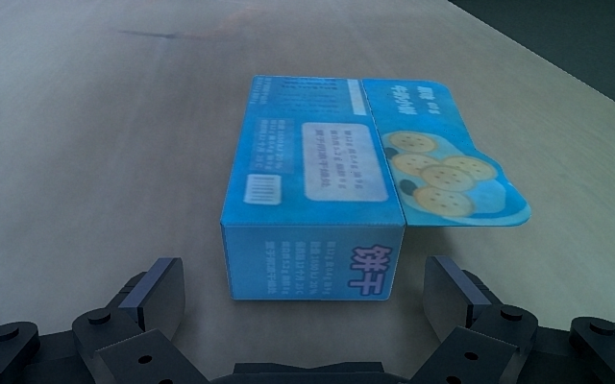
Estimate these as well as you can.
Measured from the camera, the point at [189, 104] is 283 mm away.
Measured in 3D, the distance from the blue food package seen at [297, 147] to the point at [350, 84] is 69 mm.
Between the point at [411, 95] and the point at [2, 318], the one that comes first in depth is the point at [2, 318].
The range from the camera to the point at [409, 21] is 450 mm.
